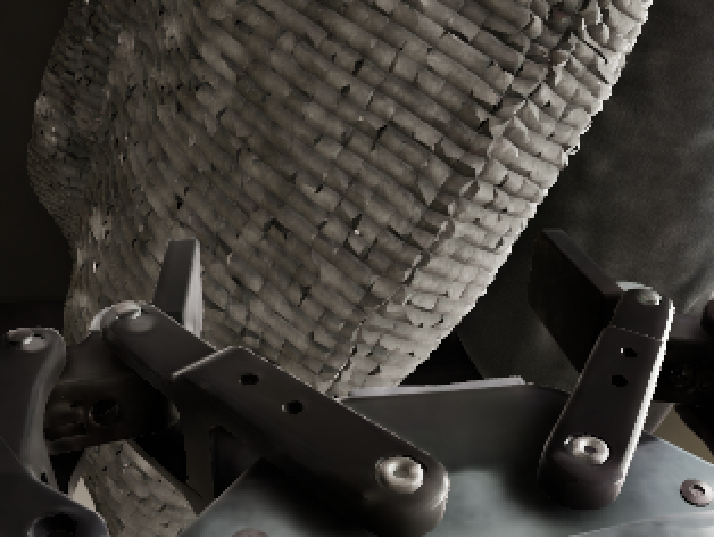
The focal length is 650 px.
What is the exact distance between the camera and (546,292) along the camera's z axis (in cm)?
16.0

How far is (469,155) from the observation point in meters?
0.281

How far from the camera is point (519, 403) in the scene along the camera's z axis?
3.90 inches

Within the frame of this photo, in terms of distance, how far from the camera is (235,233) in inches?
12.97

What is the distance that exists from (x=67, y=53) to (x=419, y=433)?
1.884 feet

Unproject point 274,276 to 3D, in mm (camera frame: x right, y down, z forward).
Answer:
(-41, 4, 324)

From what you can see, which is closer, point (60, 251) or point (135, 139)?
point (135, 139)

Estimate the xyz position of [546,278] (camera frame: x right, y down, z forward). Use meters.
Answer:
(0.048, 0.003, 0.160)

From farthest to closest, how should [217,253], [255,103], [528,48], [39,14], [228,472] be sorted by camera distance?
[39,14] > [217,253] > [255,103] > [528,48] > [228,472]

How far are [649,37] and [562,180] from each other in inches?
5.79

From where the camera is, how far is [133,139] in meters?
0.388

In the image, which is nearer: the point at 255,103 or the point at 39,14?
the point at 255,103

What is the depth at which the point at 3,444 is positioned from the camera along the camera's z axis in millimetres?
78

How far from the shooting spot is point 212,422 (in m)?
0.091

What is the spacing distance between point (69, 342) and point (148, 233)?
114 mm

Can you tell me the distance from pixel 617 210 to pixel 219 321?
13.56 inches

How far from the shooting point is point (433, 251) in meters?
0.296

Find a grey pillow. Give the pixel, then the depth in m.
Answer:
[455, 7], 0.273 m
